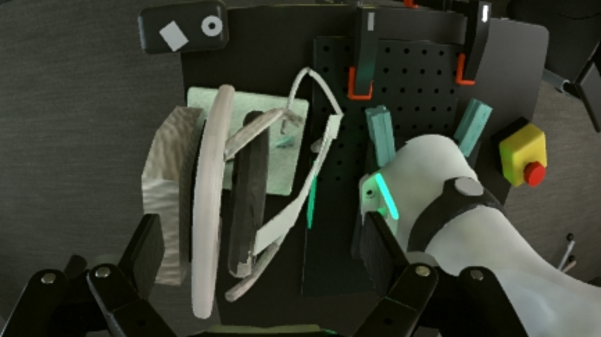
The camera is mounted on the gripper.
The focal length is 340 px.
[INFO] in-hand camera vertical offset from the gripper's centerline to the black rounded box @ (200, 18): 9.2 centimeters up
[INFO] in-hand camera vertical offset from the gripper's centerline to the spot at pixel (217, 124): 1.4 centimeters up
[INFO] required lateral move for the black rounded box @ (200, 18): left
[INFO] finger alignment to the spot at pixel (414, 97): 19.9 centimeters to the right, then 0.2 centimeters up
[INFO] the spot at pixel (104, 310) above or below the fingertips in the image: below
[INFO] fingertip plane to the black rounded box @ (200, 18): 23.4 centimeters
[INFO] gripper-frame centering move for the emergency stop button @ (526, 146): 38.4 centimeters to the right, then 4.8 centimeters down
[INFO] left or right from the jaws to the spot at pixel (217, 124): left
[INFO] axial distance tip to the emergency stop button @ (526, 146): 22.8 centimeters
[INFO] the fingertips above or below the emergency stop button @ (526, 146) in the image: below
